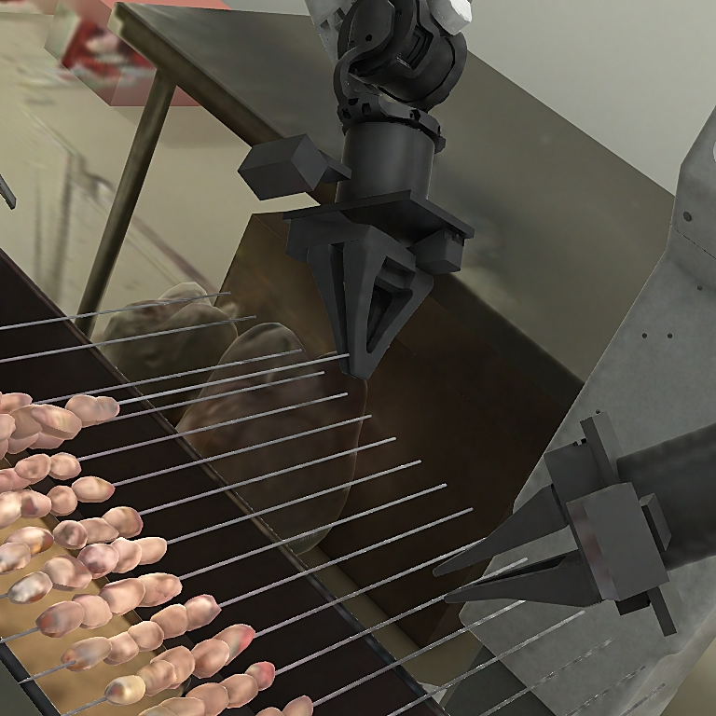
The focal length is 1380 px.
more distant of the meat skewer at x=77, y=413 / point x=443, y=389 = Point x=443, y=389
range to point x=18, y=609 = 2.5 feet
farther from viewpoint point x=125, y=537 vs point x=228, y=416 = Point x=228, y=416
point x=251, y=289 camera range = 8.3 feet
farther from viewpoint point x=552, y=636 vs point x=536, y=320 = Point x=536, y=320
